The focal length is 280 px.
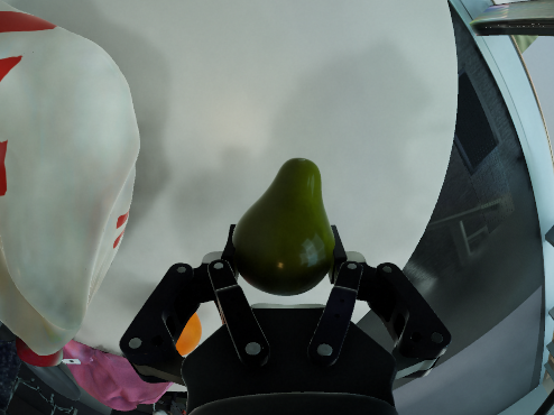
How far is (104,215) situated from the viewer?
0.505 ft

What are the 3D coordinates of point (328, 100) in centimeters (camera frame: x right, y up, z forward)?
(4.2, 8.8, 21.3)

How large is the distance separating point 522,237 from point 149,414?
209.3 centimetres

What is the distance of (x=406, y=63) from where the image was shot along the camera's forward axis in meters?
0.197

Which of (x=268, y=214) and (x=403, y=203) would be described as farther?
(x=403, y=203)

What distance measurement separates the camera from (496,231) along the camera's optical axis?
1239 mm

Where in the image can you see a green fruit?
(284, 241)

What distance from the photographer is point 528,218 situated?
1212mm

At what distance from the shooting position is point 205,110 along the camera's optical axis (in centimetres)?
21.4

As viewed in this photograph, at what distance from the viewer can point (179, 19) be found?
0.176 m

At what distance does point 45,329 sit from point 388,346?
6.547 feet

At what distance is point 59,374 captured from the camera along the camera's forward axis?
30.12 inches

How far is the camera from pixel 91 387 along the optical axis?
34.3 cm

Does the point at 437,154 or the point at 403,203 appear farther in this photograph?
the point at 403,203

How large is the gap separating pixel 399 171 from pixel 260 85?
5.86 inches

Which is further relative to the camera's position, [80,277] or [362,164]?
[362,164]

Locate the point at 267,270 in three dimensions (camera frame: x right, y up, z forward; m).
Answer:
(-0.005, -0.033, 0.141)

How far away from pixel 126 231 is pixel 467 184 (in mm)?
1361
